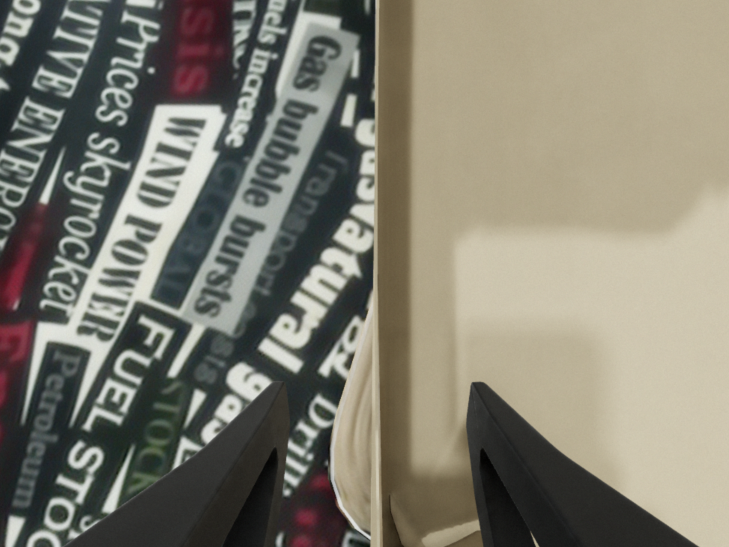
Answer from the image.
whats closer to the camera point (506, 131) or point (479, 506)
Reply in plain English.

Point (479, 506).

distance camera the tan cardboard tray at pixel (404, 529)
Reply in plain English.

About 16 centimetres from the camera.

Estimate the camera's range to point (443, 269). Reply in plain English.

Approximately 17 centimetres.

please estimate depth for point (159, 524)
Reply in plain English.

Somewhere near 6 centimetres.

How far is point (527, 270) from me, looking through this camera? Reply in plain English.

Looks like 17 centimetres.

